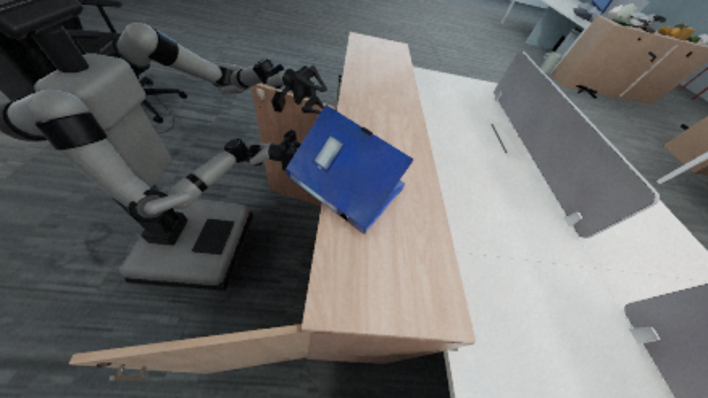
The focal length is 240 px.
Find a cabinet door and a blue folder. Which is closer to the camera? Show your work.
Cabinet door: at (170, 348), depth ≈ 49.2 cm
Blue folder: at (371, 166), depth ≈ 68.0 cm
Depths: 49.2 < 68.0
Closer: cabinet door
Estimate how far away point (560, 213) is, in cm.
110.4
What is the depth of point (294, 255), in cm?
152.8
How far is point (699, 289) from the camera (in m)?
0.677
